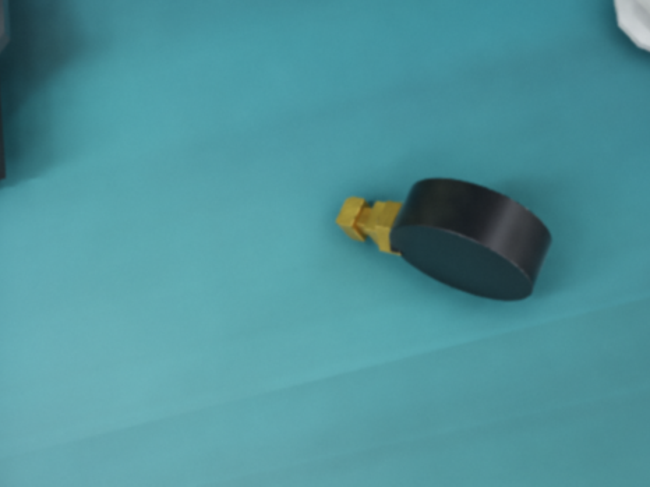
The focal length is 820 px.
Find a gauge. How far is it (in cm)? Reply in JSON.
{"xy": [456, 236], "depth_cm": 25.1}
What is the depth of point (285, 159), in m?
0.33
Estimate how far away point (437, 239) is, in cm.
26.1
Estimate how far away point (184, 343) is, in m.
0.30
